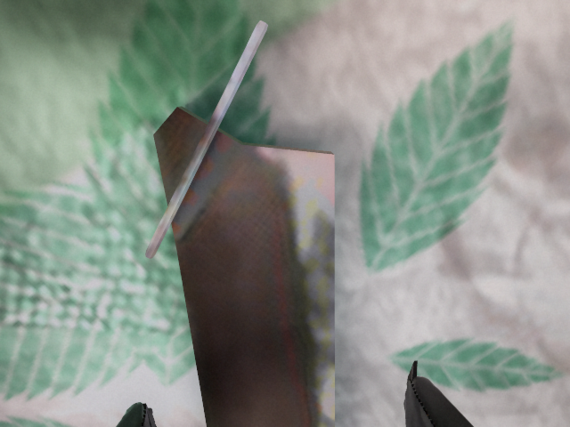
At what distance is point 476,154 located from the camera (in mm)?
100

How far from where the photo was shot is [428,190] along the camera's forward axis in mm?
102

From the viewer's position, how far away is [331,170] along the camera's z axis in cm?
9.3

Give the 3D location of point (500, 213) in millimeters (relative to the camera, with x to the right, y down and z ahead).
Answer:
(51, 0, 104)

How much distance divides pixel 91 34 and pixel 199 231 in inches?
1.81

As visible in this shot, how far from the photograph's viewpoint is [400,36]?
92 mm

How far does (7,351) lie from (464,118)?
0.401ft

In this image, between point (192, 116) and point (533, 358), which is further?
point (533, 358)

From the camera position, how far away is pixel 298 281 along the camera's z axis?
0.326 feet

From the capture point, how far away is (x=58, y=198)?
0.099m

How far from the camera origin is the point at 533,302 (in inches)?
4.31

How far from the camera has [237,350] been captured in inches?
4.07

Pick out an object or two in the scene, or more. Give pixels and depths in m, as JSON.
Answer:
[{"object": "short flat metal bar", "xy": [255, 207], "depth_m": 0.094}]

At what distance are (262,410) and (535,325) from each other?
7.2cm

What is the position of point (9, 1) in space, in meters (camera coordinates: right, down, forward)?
(-0.055, -0.042, 0.087)

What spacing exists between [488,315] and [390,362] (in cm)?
2.7
